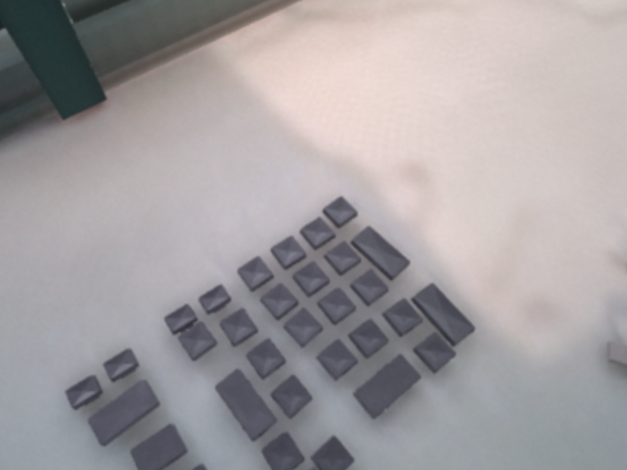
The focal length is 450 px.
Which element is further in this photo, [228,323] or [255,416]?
[228,323]

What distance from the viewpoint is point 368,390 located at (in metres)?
0.243

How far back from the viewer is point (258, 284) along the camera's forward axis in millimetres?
266

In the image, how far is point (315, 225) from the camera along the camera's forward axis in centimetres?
28.7

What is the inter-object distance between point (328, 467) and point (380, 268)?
0.370ft

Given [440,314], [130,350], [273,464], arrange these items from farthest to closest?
[440,314], [130,350], [273,464]

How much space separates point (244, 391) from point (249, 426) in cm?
1.7

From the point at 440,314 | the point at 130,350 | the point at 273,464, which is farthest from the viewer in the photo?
the point at 440,314

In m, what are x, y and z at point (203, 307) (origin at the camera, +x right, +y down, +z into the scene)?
(-0.065, 0.042, 0.259)

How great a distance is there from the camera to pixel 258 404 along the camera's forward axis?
0.772 ft

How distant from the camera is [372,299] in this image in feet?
0.873

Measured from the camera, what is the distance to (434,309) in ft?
0.875

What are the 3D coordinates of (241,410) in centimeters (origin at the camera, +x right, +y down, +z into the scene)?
(-3.8, 9.2, 23.4)

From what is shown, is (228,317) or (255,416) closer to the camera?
(255,416)

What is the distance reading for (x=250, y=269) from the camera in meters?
0.270

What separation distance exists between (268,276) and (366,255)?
0.061m

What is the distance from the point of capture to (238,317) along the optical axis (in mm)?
256

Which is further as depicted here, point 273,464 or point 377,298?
point 377,298

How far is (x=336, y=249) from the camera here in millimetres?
280

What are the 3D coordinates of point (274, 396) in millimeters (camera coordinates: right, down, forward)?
(-21, 85, 238)

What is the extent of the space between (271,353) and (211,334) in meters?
0.036

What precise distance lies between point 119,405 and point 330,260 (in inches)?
5.59

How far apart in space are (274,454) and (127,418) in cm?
7.8
